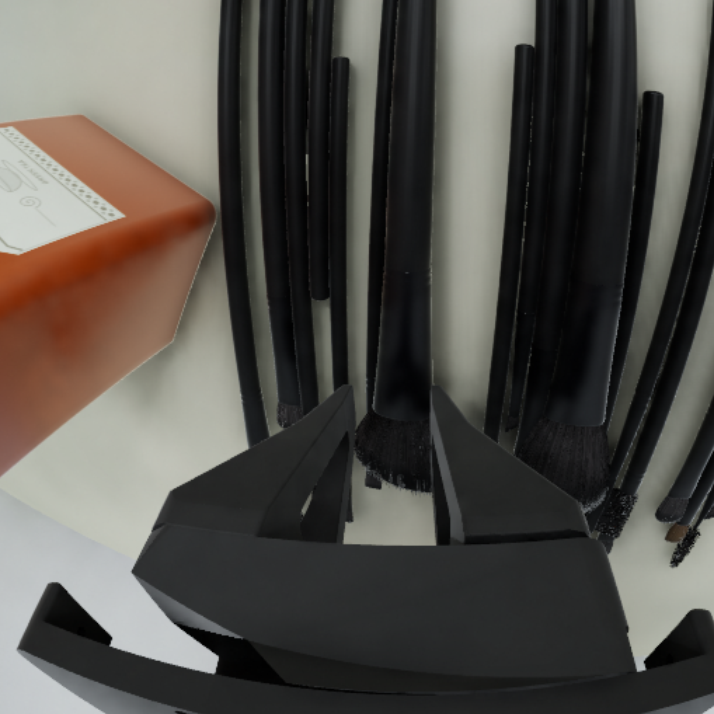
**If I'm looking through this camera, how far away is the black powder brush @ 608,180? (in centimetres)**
10 centimeters.

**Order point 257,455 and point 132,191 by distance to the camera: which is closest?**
Point 257,455.

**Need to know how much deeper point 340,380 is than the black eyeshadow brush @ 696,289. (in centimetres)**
5 centimeters.

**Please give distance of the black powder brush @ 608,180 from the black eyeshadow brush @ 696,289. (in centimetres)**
4 centimeters.

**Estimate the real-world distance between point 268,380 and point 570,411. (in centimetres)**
11 centimeters.

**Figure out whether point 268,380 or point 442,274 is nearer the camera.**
Point 442,274.

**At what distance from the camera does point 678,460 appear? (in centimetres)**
14 centimeters.

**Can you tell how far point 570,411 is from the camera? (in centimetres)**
13 centimeters.

